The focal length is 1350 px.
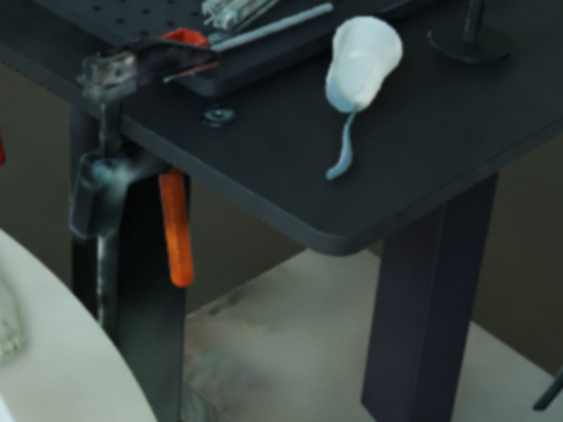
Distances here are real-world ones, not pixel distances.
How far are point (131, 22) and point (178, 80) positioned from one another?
0.070 metres

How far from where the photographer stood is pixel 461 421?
1611 mm

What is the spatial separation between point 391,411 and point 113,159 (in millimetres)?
756

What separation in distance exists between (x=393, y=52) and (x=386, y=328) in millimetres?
653

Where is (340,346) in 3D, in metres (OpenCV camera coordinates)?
(0.072, 0.167, 1.699)

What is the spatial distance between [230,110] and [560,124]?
0.221m

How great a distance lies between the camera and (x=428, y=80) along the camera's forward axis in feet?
3.119

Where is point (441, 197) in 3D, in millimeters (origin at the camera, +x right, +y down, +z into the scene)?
(98, -8, 847)

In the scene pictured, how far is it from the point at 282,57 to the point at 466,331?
2.189 ft

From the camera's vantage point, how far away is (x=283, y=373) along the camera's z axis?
64.92 inches

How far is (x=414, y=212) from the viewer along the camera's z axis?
831mm

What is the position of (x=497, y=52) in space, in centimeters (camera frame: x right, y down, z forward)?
(15.1, -11.2, 96.7)

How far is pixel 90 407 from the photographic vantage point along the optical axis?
0.820 m

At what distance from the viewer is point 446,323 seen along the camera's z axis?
58.33 inches

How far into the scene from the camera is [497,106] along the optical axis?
92.7cm

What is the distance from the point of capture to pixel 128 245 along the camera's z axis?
108.6 cm

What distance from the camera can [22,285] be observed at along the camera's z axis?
90.9 centimetres
